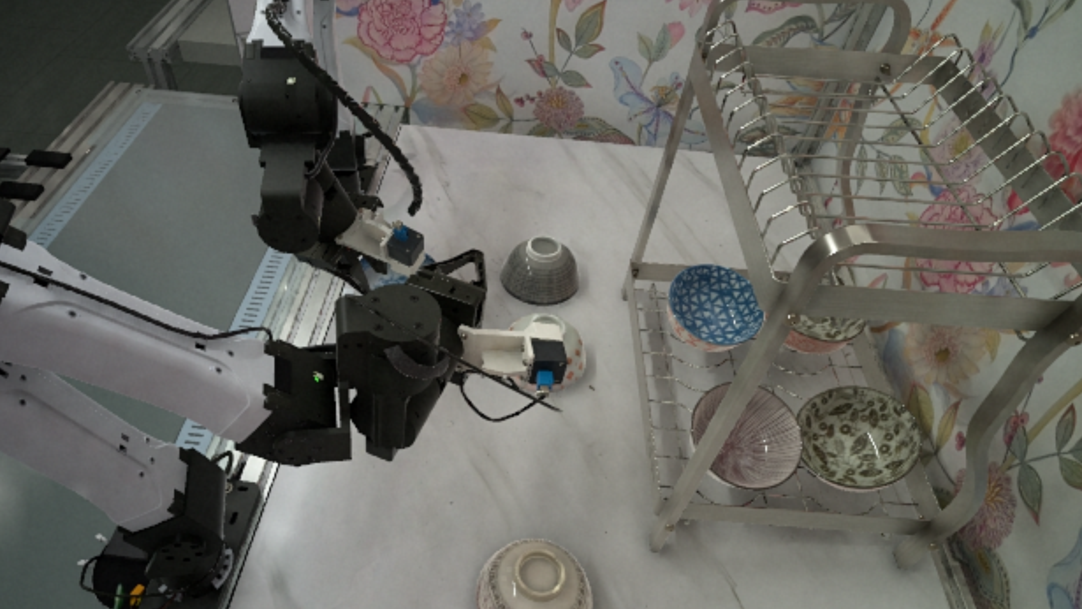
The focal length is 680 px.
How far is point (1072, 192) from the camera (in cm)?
66.6
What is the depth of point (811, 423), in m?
0.738
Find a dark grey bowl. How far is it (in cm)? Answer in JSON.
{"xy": [526, 273], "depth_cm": 93.0}
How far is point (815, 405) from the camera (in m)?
0.730
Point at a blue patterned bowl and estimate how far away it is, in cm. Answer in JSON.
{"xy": [706, 315], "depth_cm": 86.5}
